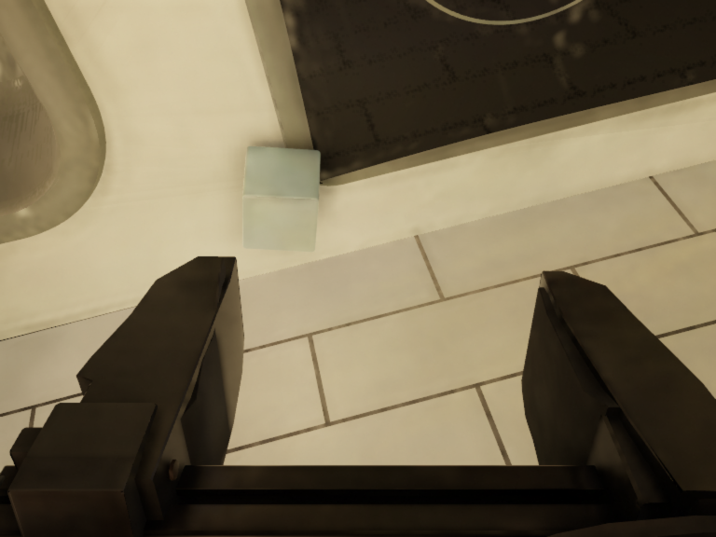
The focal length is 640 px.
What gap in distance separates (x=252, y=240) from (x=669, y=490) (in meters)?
0.155

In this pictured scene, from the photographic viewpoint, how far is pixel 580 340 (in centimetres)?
8.9

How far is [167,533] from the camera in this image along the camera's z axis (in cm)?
7.3

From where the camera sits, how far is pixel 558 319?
9.7 cm

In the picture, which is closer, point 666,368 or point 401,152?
point 666,368

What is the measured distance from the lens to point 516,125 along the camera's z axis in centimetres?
22.0

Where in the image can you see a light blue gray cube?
(291, 183)

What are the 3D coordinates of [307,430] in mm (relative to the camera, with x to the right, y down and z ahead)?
(-16, 52, 203)

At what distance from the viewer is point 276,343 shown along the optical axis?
22.7 cm

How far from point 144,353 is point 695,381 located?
0.239 feet

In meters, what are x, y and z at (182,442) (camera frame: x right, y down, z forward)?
(-0.022, 0.022, 0.080)

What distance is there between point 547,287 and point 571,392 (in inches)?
0.84

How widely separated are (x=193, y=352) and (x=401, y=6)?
132 millimetres

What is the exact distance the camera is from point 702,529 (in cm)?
6.0

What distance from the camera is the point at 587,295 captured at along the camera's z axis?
0.100 metres

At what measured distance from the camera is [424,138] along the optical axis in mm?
215

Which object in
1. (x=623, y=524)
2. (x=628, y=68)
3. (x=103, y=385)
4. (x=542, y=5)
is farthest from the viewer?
(x=628, y=68)

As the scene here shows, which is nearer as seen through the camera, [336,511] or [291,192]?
[336,511]
